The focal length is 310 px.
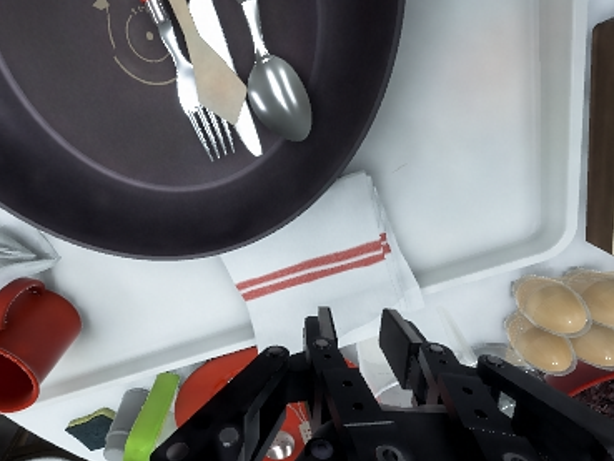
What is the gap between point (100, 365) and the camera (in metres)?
0.34

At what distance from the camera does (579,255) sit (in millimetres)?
337

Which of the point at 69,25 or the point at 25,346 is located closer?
the point at 69,25

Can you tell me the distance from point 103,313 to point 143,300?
4.9cm

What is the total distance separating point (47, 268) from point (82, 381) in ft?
0.48

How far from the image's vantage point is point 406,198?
0.29 metres

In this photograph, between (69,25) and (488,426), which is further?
(69,25)

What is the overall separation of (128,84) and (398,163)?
0.22 m

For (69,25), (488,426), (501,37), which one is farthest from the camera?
(501,37)

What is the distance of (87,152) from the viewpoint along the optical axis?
0.24m

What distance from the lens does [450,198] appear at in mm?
293

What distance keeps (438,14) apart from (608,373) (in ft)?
1.29

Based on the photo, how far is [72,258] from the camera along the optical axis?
0.29 m

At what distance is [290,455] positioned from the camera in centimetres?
43.1

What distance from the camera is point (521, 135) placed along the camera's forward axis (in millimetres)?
275

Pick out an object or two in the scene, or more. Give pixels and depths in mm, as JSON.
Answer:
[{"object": "green bottle", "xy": [145, 438], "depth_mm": 293}, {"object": "wooden utensil", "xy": [213, 95], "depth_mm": 230}, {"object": "knife", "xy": [200, 14], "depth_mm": 211}, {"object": "spoon", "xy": [265, 87], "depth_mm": 236}]

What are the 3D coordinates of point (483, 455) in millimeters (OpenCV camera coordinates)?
(37, 48, 67)

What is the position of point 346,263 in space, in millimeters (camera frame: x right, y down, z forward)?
(34, 32, 291)
